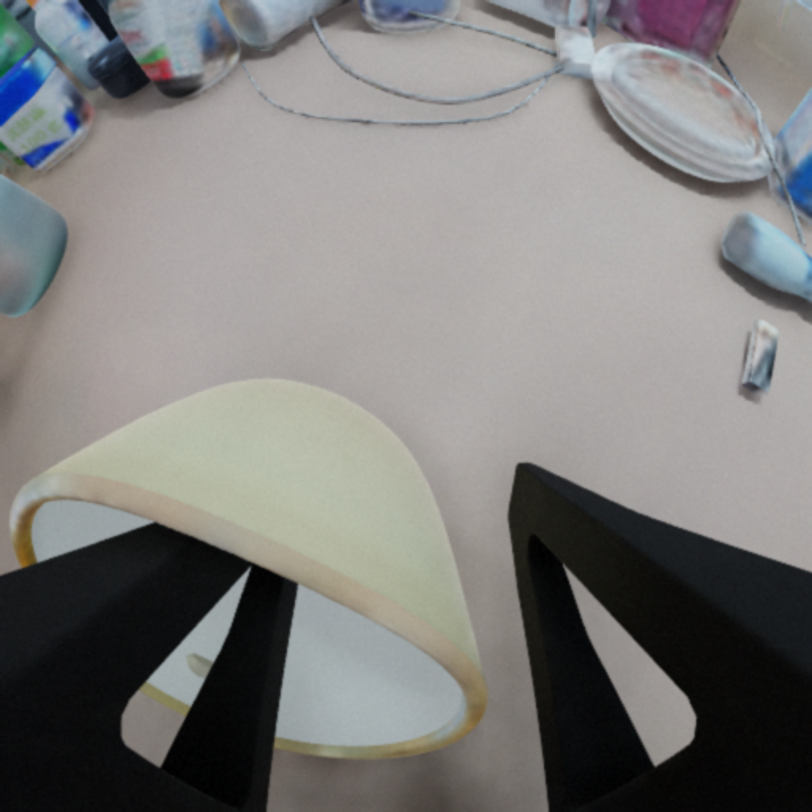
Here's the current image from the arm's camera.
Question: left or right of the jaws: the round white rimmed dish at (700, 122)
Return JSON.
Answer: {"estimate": "right"}

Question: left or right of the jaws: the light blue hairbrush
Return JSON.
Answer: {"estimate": "right"}

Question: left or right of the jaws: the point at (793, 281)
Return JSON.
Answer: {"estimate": "right"}

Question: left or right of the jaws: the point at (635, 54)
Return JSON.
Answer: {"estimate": "right"}

